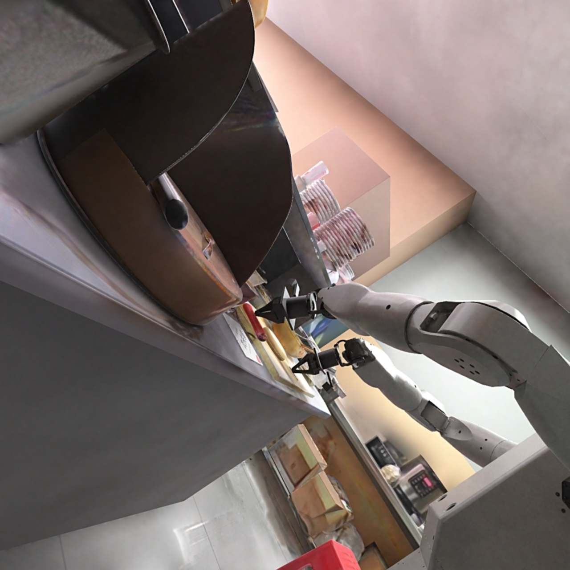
> Report the point-to-point distance between the red handled cleaver seen at [262, 333] and the dark curved metal sheet seen at [205, 123]. (in cm) Round it.
Roughly 59 cm
> I need to know: is the dark curved metal sheet seen at [205, 123] over 80 cm from the camera? Return a boolean.
False
> the depth at the red handled cleaver seen at [262, 333] (cm)? Round it.
Roughly 92 cm
> The white paper bag seen at [240, 334] is how far from the camera (cm)? Round it.
Roughly 84 cm
> distance from camera to the cardboard box seen at [319, 503] (cm)? Round it.
Roughly 230 cm
> For this image, determine the depth of the surface at [90, 409]. (in cm) Round it.
Roughly 58 cm
> In this photo, does the surface at [155, 375] lie less than 100 cm from the point the shot was taken from? Return a boolean.
True
> Distance of the surface at [55, 320] from the lens (cm)? Round it.
Roughly 39 cm
